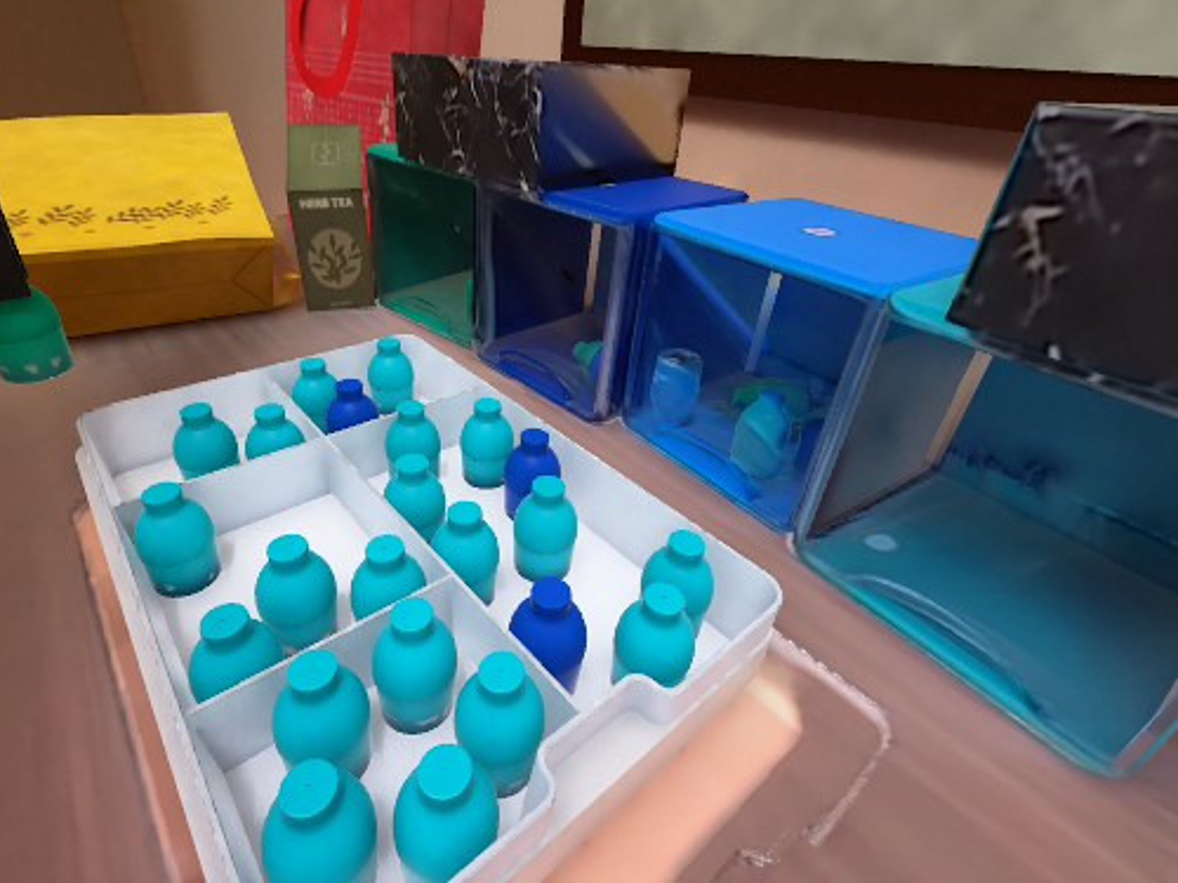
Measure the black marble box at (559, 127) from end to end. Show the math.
Actual size ≈ 17.9 cm
Endpoints: (395, 117), (680, 135)
Size in pixels = √((680 - 395)² + (135 - 117)²) = 286 px
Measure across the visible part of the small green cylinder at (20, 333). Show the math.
Actual size ≈ 3.1 cm
Endpoints: (9, 301), (38, 381)
Size in pixels = √((38 - 9)² + (381 - 301)²) = 85 px
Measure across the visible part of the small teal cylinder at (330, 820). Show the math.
Actual size ≈ 2.5 cm
Endpoints: (263, 820), (376, 820)
Size in pixels = 376 - 263 = 113 px
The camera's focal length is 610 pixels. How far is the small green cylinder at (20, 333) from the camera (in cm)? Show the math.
Distance from the camera = focal length · actual size / size in pixels = 610 · 3.1 / 85 = 22.2 cm
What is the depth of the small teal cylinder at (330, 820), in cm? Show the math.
Distance from the camera = focal length · actual size / size in pixels = 610 · 2.5 / 113 = 13.5 cm
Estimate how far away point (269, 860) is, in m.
0.132
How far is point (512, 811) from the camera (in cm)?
16.9
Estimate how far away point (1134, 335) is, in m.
0.153
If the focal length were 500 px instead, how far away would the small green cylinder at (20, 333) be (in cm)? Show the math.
Distance from the camera = focal length · actual size / size in pixels = 500 · 3.1 / 85 = 18.2 cm
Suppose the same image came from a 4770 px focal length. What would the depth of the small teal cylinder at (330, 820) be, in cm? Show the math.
Distance from the camera = focal length · actual size / size in pixels = 4770 · 2.5 / 113 = 105.5 cm
